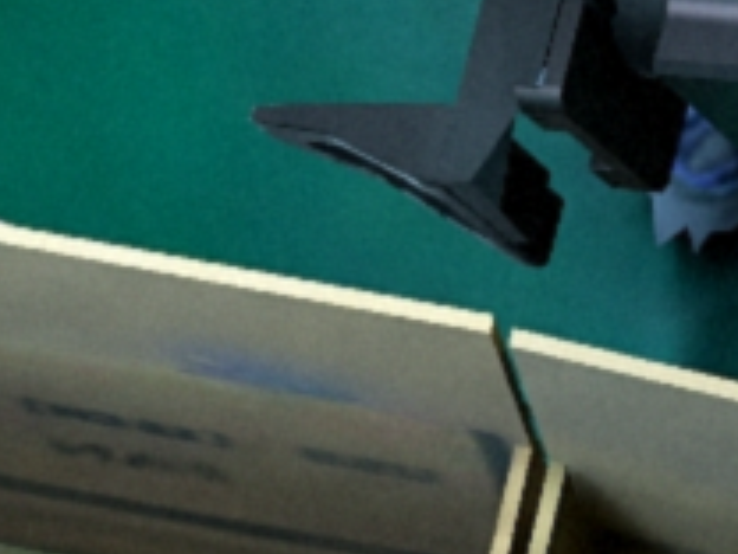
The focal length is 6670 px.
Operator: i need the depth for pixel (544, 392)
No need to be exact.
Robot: 1.5 m
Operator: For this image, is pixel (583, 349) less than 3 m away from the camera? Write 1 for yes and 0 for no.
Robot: 1
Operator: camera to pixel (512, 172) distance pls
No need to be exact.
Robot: 1.7 m
